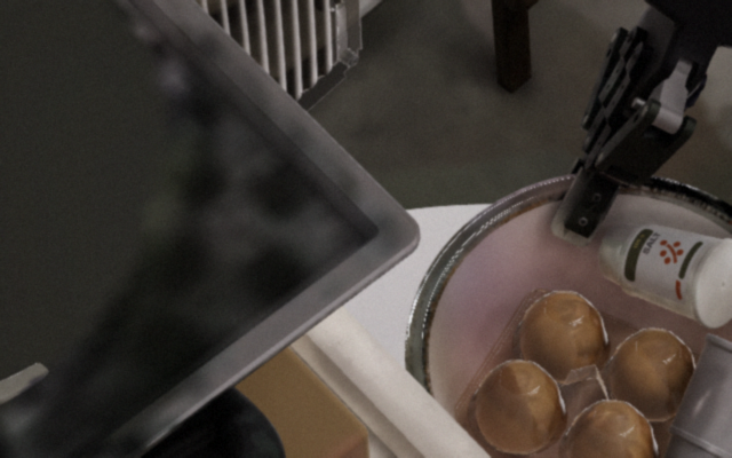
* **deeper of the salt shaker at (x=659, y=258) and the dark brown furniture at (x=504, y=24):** the dark brown furniture
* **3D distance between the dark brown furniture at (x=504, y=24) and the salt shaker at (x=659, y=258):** 1.6 m
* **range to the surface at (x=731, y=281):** 1.3 m
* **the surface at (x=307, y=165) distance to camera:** 0.8 m
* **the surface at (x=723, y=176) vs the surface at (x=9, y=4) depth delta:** 2.1 m
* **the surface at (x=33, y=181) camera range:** 0.8 m
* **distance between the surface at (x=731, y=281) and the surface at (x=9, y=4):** 0.6 m
